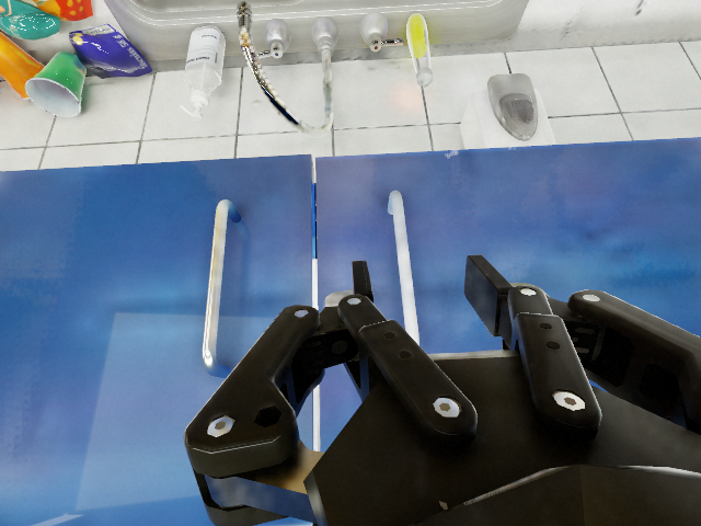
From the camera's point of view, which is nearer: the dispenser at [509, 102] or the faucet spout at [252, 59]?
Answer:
the faucet spout
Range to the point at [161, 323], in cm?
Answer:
Around 21.8 centimeters.
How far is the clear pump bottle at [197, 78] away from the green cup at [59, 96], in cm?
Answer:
It's about 36.0 centimeters.
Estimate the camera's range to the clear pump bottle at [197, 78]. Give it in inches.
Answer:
Looks like 26.8 inches.
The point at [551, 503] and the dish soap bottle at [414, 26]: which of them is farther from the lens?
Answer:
The farther one is the dish soap bottle at [414, 26].
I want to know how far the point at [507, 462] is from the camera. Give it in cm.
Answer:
It's 6.8 centimeters away.
